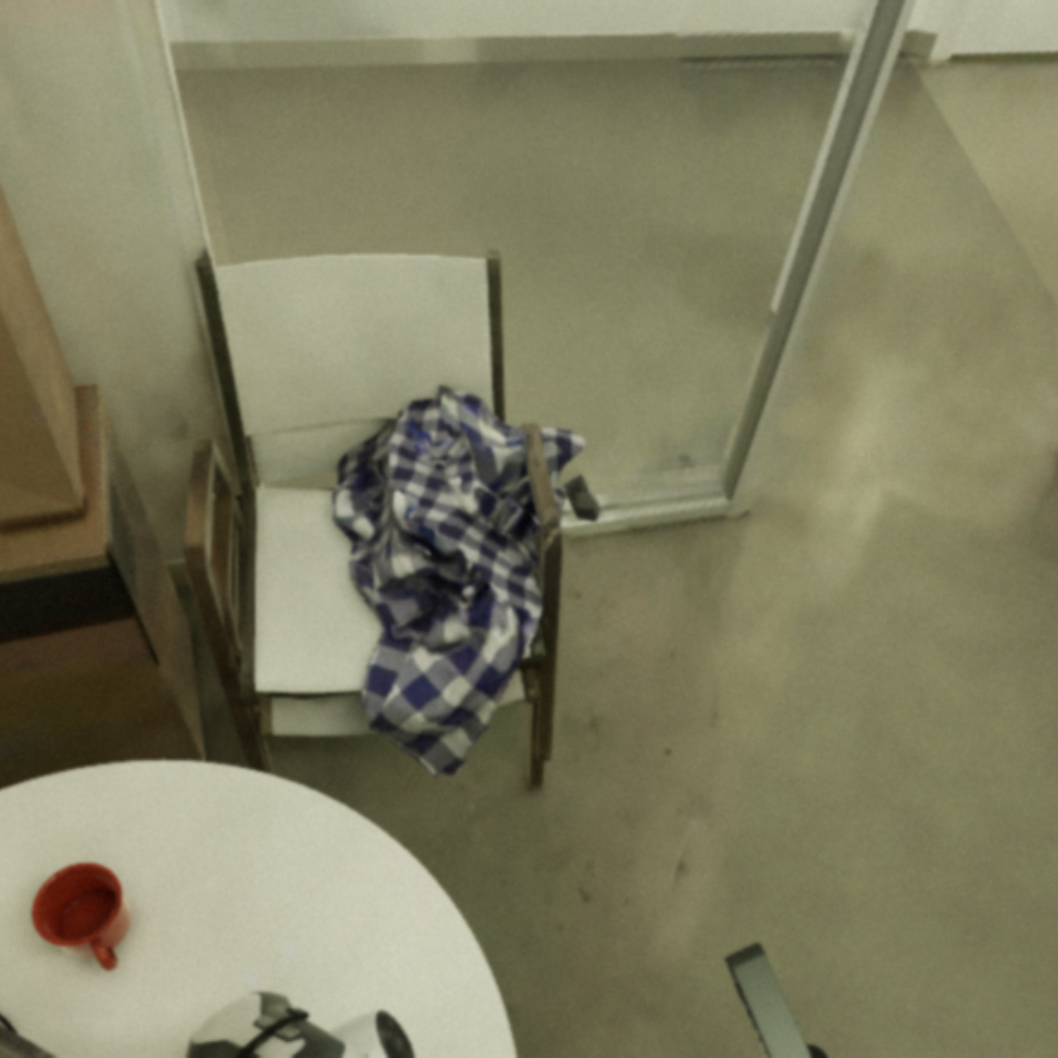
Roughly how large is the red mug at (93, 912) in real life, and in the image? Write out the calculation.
Actual size ≈ 11.0 cm
Edges: (40, 888), (128, 929)
Apparent size = √((128 - 40)² + (929 - 888)²) = 97 px
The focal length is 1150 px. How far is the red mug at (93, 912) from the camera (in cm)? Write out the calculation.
Depth = focal length × actual size / apparent size = 1150 × 11.0 / 97 = 130.4 cm
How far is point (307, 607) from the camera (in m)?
1.827
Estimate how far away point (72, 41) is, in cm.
143.6
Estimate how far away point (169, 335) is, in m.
1.870
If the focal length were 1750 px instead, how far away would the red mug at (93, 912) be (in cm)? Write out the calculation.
Depth = focal length × actual size / apparent size = 1750 × 11.0 / 97 = 198.5 cm
